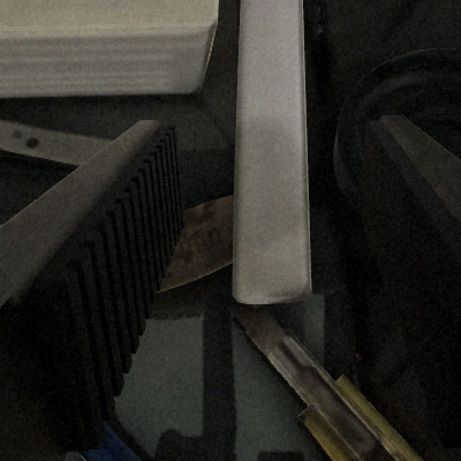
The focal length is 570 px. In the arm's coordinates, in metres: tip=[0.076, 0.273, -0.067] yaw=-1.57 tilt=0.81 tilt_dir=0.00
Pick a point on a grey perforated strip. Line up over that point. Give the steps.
Grey perforated strip: at (67, 146)
Going straight down, the gripper lands at: (273, 219)
Error right in the image ≈ -0.061 m
Error up in the image ≈ 0.035 m
Image right, in the arm's axes = (cos(yaw), sin(yaw)) = (cos(-1.57), sin(-1.57)) = (0.001, -1.000)
Image up, in the arm's axes = (-sin(yaw), cos(yaw)) = (1.000, 0.001)
Move = error right · image right + error up · image up = -0.061 · (0.001, -1.000) + 0.035 · (1.000, 0.001) = (0.035, 0.061) m
Target = tip + move = (0.076, 0.273) + (0.035, 0.061) = (0.111, 0.334) m
Distance to move = √(0.035² + 0.061²) = 0.070 m
Lined up to begin with (within 0.02 m)? 0.070 ≥ 0.02, so no
